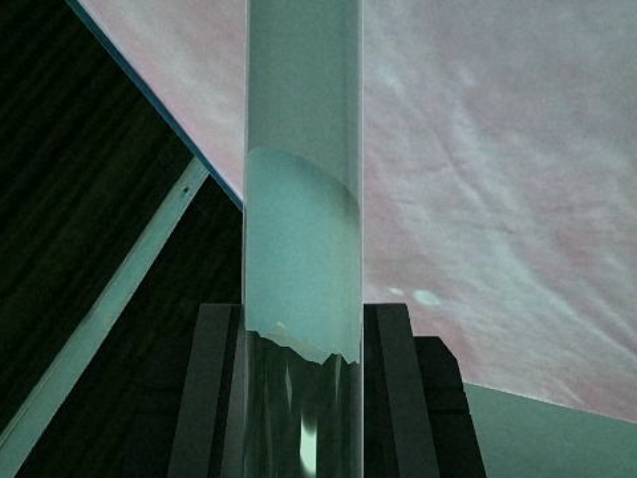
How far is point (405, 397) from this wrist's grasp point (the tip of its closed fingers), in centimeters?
2.3

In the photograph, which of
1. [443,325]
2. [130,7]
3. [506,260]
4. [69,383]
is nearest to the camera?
[130,7]

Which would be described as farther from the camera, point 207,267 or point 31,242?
point 207,267

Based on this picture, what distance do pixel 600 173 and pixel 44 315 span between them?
2.613ft

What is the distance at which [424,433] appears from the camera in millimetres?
90

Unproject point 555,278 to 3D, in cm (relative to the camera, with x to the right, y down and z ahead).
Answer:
(18.4, 3.0, 53.8)

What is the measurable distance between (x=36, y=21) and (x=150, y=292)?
1.517 feet

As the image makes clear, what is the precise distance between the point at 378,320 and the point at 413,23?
0.999 feet

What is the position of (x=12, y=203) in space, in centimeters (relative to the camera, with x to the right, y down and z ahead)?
(-38.0, -4.4, 84.2)

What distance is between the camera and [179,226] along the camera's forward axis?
3.790ft

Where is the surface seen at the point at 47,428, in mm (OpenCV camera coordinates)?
(-398, 277, 996)

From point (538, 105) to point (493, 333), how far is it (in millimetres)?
330

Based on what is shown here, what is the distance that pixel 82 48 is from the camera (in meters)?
0.863

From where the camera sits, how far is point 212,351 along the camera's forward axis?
0.332ft

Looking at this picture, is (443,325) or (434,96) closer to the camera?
(434,96)

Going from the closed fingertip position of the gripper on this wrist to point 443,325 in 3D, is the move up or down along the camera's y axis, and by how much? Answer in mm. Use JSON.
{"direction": "down", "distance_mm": 67}

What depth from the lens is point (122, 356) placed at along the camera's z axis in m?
1.046

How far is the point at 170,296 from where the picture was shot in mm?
1089

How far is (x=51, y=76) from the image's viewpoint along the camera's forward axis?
0.832m

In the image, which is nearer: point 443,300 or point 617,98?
point 617,98

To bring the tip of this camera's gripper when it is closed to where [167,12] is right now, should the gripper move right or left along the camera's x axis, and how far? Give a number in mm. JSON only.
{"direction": "left", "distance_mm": 98}

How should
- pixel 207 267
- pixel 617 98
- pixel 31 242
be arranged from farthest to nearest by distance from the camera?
1. pixel 207 267
2. pixel 31 242
3. pixel 617 98

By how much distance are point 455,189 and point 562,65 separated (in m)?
0.147

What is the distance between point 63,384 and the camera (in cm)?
102.1

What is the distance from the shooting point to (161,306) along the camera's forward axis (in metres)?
1.081

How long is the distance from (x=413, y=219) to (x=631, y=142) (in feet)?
0.650

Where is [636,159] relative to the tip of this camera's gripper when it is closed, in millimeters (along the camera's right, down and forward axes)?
(184, -67, 282)
